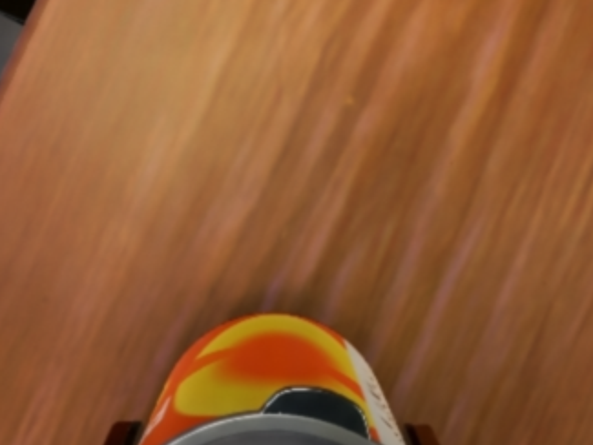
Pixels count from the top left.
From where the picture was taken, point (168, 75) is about 16.2 centimetres away.
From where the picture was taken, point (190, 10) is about 15.9 centimetres away.
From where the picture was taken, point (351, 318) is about 17.6 centimetres away.
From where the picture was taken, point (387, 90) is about 16.6 centimetres away.
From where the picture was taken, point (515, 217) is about 17.4 centimetres away.
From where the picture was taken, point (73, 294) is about 17.2 centimetres away.
